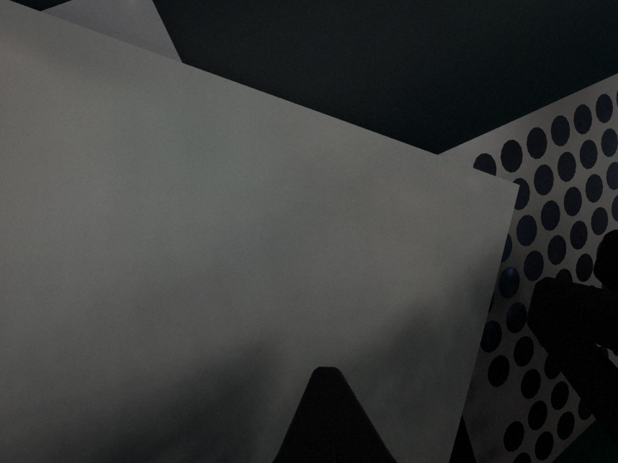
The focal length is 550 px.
Guess how far pixel [417, 259] is from the lens. Answer in a sentence.
Answer: The distance between the lens and pixel [417, 259] is 150 millimetres.
Where along the depth axis is pixel [578, 281], counting from the camera? Answer in a sentence.
Answer: From the lens, pixel [578, 281] is about 190 millimetres away.
If you measured straight from pixel [490, 276] to pixel [578, 281] with a ruler, what would you get? Answer in a sentence.
Answer: The direct distance between pixel [490, 276] and pixel [578, 281] works out to 46 millimetres.
please estimate depth for pixel [598, 71]
Answer in a sentence.
Answer: From the lens, pixel [598, 71] is about 190 millimetres away.
